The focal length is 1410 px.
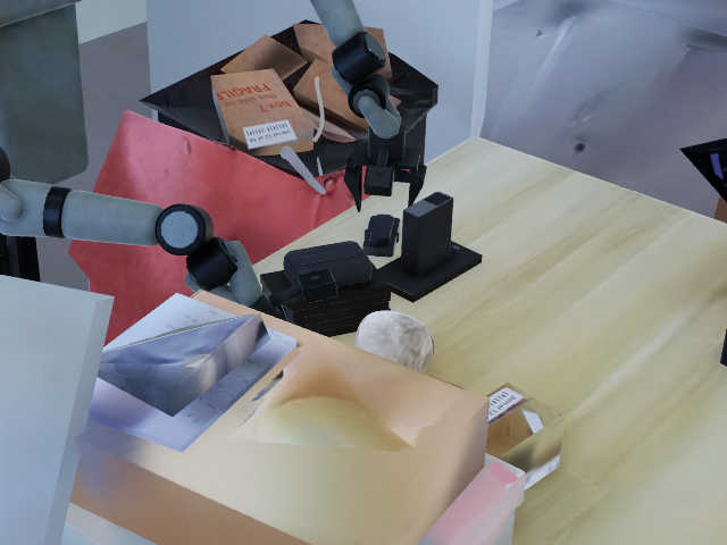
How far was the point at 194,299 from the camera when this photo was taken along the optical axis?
1478 millimetres

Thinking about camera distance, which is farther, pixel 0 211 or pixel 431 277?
pixel 431 277

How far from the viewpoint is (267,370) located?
4.486ft

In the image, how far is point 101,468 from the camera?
50.23 inches

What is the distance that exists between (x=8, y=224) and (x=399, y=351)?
1.749ft

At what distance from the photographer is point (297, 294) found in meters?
1.79

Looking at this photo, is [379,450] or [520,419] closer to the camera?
[379,450]

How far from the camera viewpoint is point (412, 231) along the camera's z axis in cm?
208.4

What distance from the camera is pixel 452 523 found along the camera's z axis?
1316 mm

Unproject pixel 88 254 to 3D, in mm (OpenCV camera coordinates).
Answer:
(-573, -37, 2932)

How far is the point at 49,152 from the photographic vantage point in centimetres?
207.0

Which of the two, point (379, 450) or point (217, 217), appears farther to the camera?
point (217, 217)

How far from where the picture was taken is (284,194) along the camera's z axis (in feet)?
9.12

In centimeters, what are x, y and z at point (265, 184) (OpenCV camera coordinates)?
(-19.3, -17.3, 277.2)

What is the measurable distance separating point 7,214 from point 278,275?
43.2 cm

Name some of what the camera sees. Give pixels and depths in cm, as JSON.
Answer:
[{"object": "carton", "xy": [248, 109], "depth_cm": 280.2}, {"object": "silvery-grey wedge", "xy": [141, 377], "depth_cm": 129.2}, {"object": "small black container", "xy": [382, 235], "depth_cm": 220.1}, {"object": "dark grey power bank", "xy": [427, 225], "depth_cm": 209.0}]

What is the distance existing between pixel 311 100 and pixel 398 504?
1.87 metres

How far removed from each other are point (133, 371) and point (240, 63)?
1737 mm
